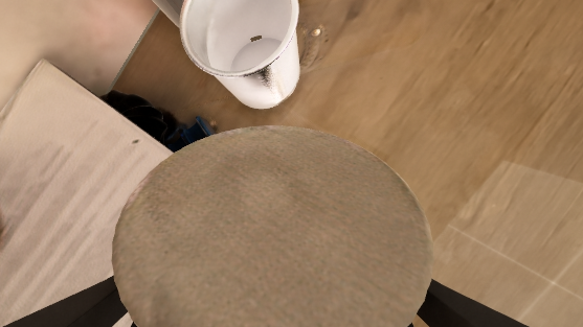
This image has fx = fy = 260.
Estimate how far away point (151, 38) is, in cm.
30.7
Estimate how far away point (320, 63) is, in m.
0.268
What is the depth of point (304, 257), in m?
0.064
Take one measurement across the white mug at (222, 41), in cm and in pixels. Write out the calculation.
Actual size: about 8.4 cm
Edge pixels: (182, 41), (297, 41)
Size in the image = 297 - 182 = 115 px
